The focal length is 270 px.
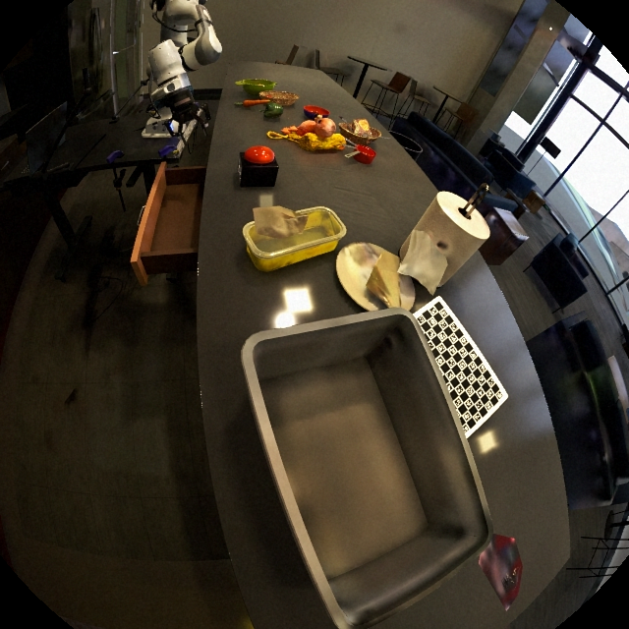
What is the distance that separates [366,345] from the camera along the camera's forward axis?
490 millimetres

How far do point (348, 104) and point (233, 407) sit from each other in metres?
1.912

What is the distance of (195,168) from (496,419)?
1228 millimetres

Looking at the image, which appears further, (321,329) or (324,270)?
(324,270)

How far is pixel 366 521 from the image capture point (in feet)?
1.255

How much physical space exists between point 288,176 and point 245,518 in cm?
90.6

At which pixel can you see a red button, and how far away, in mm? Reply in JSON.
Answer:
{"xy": [259, 161], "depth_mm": 670}

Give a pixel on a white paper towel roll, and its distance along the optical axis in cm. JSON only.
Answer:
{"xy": [452, 239], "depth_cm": 54.9}

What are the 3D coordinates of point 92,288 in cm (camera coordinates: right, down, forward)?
(-142.9, -16.8, 134.8)

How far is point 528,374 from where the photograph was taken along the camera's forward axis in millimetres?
653

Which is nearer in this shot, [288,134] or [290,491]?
[290,491]

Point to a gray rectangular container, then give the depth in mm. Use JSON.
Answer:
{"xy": [373, 392], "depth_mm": 512}

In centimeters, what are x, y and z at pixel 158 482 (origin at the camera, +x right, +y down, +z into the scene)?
(-74.5, 80.2, 98.3)

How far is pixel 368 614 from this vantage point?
0.639 ft

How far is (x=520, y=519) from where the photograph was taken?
1.370 ft

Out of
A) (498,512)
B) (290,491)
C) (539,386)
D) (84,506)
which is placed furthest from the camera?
(84,506)

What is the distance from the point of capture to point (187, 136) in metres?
0.932

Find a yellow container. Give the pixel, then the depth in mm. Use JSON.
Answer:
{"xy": [320, 249], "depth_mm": 634}

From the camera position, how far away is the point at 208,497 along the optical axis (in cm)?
101.7

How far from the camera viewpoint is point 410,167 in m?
1.096

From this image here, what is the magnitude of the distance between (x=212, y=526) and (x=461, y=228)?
149.2 centimetres
